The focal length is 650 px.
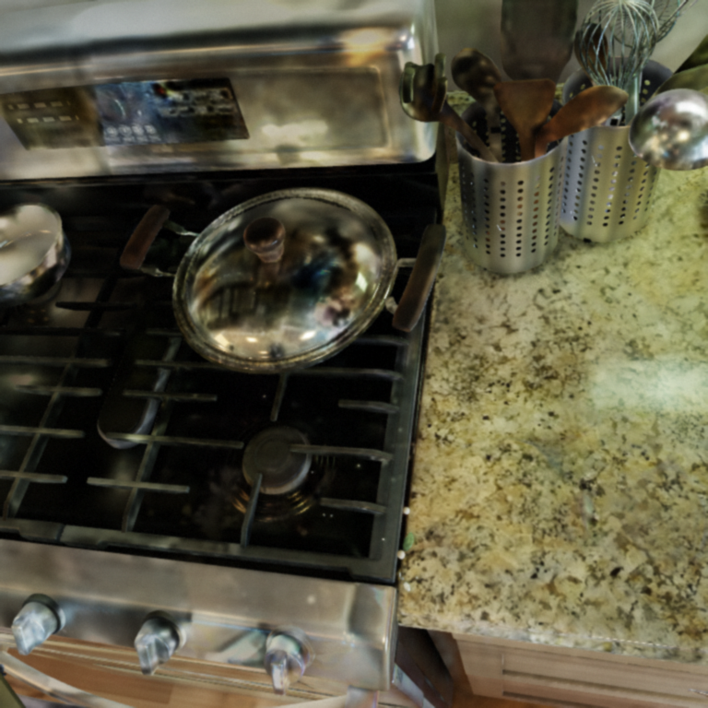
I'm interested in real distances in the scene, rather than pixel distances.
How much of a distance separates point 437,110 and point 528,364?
11.76 inches

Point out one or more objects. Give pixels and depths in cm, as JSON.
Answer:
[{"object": "stove grate", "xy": [16, 492], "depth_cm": 75.9}, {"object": "silver ladle", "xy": [663, 144], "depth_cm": 58.7}, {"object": "pan lid", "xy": [260, 274], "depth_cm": 72.8}, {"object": "utensil holder", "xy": [477, 181], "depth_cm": 71.2}, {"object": "large pan", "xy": [412, 293], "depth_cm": 67.4}]

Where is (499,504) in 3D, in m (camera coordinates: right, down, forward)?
(0.149, 0.155, 0.667)

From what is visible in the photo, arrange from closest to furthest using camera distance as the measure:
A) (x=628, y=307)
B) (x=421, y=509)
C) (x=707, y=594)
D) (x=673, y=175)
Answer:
(x=707, y=594) < (x=421, y=509) < (x=628, y=307) < (x=673, y=175)

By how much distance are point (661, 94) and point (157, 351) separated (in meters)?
0.65

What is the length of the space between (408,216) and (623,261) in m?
0.28

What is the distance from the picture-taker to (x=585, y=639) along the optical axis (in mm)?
588

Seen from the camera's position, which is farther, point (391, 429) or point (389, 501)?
point (391, 429)

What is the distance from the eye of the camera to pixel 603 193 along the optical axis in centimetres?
75.0

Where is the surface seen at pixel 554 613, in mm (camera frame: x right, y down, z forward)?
(186, 241, 603)

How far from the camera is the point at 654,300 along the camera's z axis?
761 millimetres

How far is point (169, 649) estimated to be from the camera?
64.3cm

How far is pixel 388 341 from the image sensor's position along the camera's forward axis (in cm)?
77.5

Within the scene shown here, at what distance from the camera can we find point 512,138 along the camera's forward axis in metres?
0.79

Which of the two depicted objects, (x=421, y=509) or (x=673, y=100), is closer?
(x=673, y=100)

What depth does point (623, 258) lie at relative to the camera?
802mm

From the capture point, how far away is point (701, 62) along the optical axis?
64.4 centimetres

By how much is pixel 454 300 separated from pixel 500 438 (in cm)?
19.6
